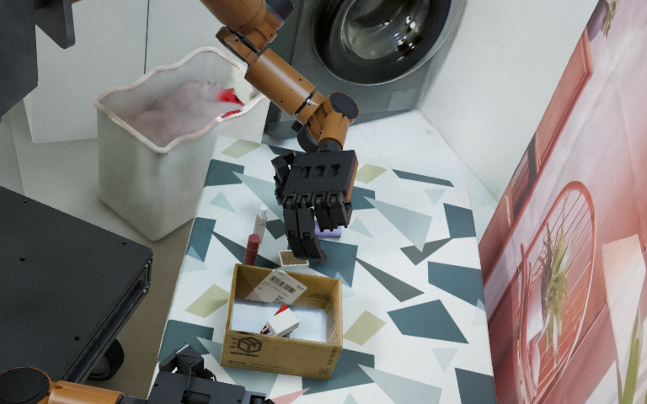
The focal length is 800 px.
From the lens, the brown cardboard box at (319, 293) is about 148 centimetres away.
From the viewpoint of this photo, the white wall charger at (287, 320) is 142 centimetres away.
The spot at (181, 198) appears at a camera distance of 218 centimetres.
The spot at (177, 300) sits 149 centimetres from the camera.
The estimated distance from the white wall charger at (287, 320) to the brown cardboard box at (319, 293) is 9 centimetres.
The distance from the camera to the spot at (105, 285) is 159 centimetres.
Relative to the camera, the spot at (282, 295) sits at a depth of 148 centimetres.
